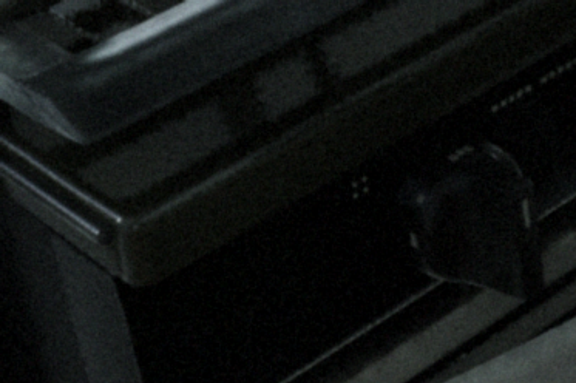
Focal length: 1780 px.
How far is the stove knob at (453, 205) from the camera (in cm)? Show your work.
True size ≈ 5.0 cm
Edge pixels: (398, 191), (538, 228)
Apparent size = √((538 − 398)² + (228 − 191)²) = 145 px
Distance from the camera = focal length × true size ÷ apparent size = 1780 × 5.0 ÷ 145 = 61.4 cm
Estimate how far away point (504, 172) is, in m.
0.60
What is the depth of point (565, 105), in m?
0.66
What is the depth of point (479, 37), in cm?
59.7
